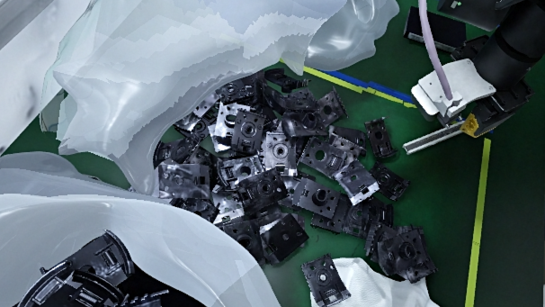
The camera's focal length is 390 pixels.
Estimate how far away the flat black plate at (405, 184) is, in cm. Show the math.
Actual size ≈ 5.2 cm
Edge pixels: (370, 170), (403, 193)
Size in pixels = √((403 − 370)² + (193 − 170)²) = 40 px
Distance from the camera = focal length × actual size ÷ size in pixels = 390 × 5.2 ÷ 40 = 50.7 cm
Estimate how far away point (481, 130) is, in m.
0.477
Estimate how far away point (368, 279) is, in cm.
44.2
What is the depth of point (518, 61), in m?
0.408
